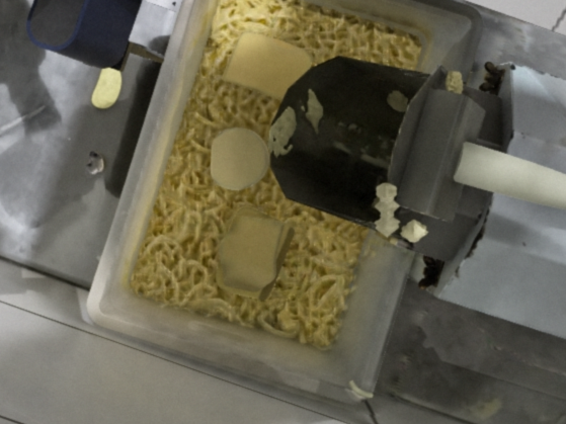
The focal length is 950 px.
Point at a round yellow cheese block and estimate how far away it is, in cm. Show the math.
Pixel: (249, 152)
Opposite edges: (239, 127), (239, 189)
Size in pixels = 189 - 127 = 62 px
Real size ~ 7.1 cm
Depth = focal length * real size / size in pixels = 950 * 7.1 / 62 = 108.8 cm
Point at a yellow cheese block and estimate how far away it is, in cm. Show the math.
Pixel: (266, 62)
Opposite edges: (258, 93), (277, 39)
Size in pixels = sqrt((277 - 258)**2 + (93 - 39)**2) = 57 px
Real size ~ 6.7 cm
Depth = focal length * real size / size in pixels = 950 * 6.7 / 57 = 111.7 cm
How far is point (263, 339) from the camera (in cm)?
110.2
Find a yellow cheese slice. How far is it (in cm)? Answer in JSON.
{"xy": [106, 95], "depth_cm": 118.8}
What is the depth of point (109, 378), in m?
0.84
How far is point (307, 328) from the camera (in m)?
1.14
